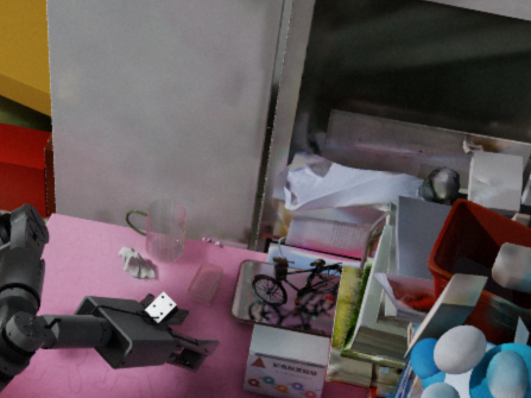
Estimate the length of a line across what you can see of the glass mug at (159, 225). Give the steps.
Real span: about 9.9 cm
Edge pixels: (150, 203), (174, 259)
Span in pixels = sqrt((174 - 150)^2 + (259 - 203)^2) = 61 px
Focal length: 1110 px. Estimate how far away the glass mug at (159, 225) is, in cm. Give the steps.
Depth = focal length * real span / span in pixels = 1110 * 9.9 / 61 = 180.1 cm
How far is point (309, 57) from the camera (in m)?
1.597
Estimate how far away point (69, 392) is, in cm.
155.8
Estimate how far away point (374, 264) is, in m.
1.526
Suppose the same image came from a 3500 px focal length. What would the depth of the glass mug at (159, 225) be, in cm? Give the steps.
Depth = focal length * real span / span in pixels = 3500 * 9.9 / 61 = 568.0 cm
